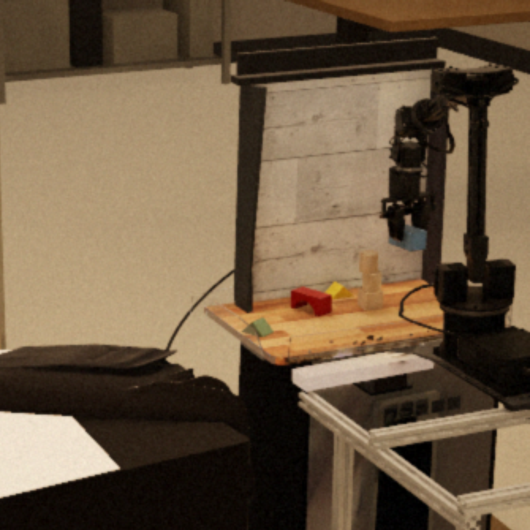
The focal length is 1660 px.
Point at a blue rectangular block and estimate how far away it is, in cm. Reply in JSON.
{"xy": [415, 242], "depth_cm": 253.0}
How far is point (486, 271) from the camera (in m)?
2.27
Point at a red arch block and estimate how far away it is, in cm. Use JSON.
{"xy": [298, 298], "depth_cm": 259.1}
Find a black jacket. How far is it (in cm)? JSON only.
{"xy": [64, 372], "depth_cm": 240.4}
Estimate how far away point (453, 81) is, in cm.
221.6
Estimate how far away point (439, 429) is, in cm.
212.7
